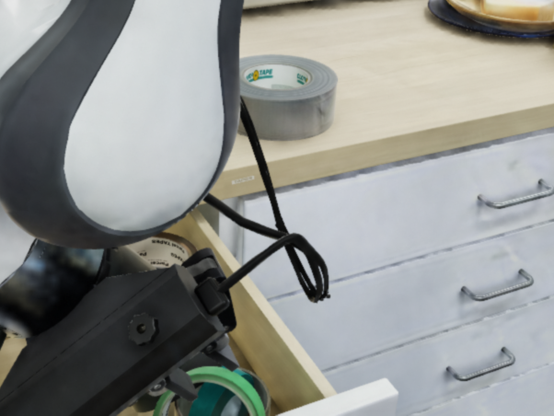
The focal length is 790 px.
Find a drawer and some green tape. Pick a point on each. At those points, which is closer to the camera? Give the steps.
Drawer: at (451, 364), depth ≈ 113.5 cm
Green tape: at (220, 377), depth ≈ 63.2 cm
Compare the depths: 63.2 < 113.5
Closer to the camera: green tape
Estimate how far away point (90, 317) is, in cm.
40.2
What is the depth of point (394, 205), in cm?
94.2
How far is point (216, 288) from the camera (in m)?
0.385
